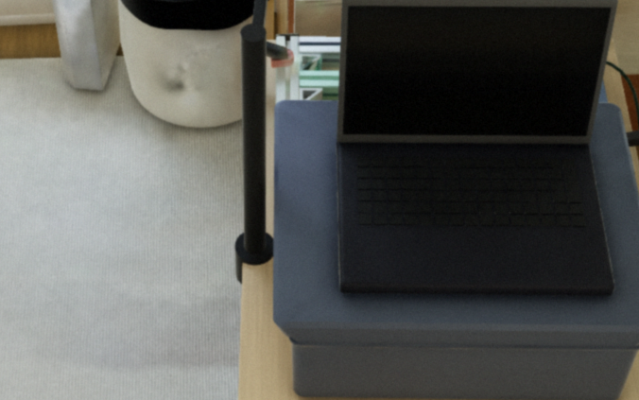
**How far is the laptop computer seen at <445, 209> from me, looking through this camera, in centimetres?**
186 cm.

**Tell me how much more distant pixel <157, 339> is than pixel <509, 12>. Measure in centimetres.**
103 cm.

**Give me the difference in range between pixel <222, 44> and pixel <466, 5>, the first being farther. Measure in centimetres.**
115 cm.

